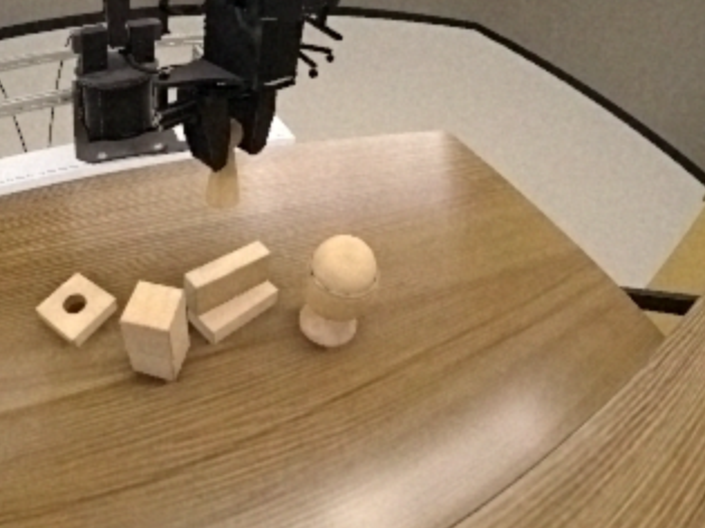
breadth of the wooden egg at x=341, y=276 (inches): 1.5
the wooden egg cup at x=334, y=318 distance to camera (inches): 11.2
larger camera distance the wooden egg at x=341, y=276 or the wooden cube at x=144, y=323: wooden egg
